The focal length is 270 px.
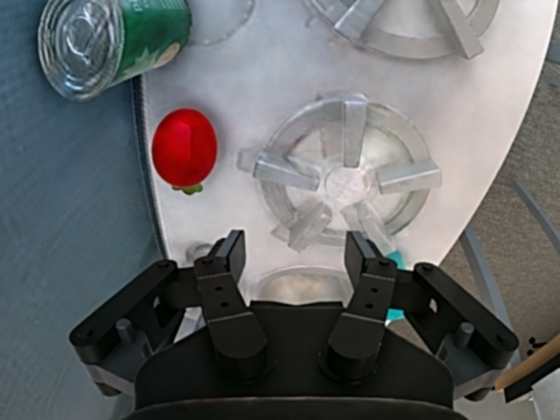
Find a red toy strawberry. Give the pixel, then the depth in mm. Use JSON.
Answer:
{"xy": [189, 155], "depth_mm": 159}

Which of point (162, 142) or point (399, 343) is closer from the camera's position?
point (399, 343)

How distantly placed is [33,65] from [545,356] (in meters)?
0.50

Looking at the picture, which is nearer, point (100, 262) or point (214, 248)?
point (214, 248)

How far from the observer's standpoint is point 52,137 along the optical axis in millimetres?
129

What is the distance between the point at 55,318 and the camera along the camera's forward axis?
5.92 inches

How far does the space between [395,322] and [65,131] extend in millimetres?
1438

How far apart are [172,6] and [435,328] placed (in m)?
0.20

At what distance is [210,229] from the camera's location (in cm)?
25.6

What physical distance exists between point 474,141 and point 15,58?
0.989ft

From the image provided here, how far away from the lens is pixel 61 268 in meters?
0.16

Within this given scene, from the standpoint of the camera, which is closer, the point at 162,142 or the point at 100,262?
the point at 162,142

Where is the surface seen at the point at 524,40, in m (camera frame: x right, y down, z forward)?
(0.168, -0.116, 0.104)

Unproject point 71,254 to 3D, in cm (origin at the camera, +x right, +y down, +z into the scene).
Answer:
(-16.7, 3.5, 17.0)

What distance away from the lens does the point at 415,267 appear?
101 mm

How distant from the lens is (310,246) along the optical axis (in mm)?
249

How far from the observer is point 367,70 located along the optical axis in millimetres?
148

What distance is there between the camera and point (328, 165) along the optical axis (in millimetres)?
192
